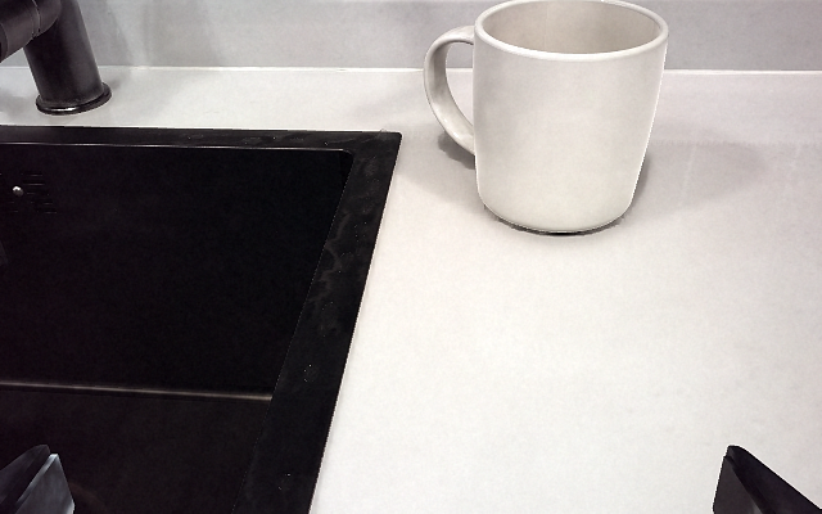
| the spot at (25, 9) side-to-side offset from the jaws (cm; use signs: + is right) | -22.4 |
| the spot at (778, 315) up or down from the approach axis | down |
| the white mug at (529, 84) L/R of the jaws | right |
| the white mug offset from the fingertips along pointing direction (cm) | 23.3 |
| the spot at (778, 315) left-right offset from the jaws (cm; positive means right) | 15.5 |
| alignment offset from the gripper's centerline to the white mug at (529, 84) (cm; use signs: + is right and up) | 5.3, -1.8 |
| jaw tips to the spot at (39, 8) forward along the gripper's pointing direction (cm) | 38.5 |
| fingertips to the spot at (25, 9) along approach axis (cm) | 37.0 |
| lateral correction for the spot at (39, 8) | left |
